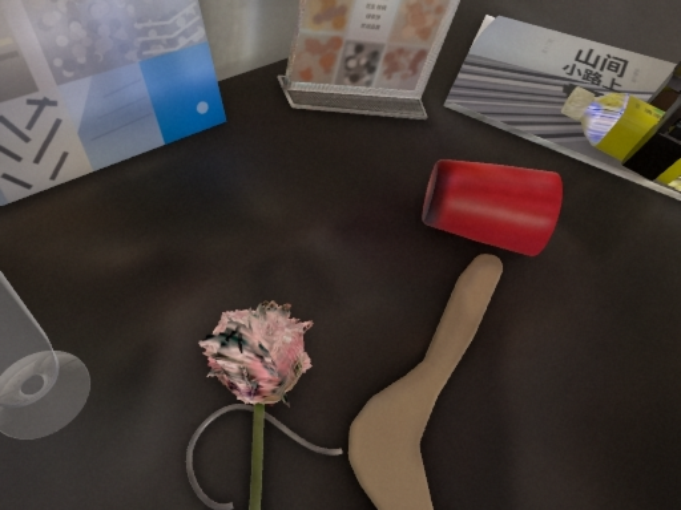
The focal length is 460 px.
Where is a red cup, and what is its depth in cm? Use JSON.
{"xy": [488, 218], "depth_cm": 37.3}
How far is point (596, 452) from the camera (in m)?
0.33
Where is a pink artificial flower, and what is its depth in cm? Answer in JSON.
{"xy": [264, 339], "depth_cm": 27.5}
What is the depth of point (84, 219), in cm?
35.5
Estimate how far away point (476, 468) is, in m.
0.31
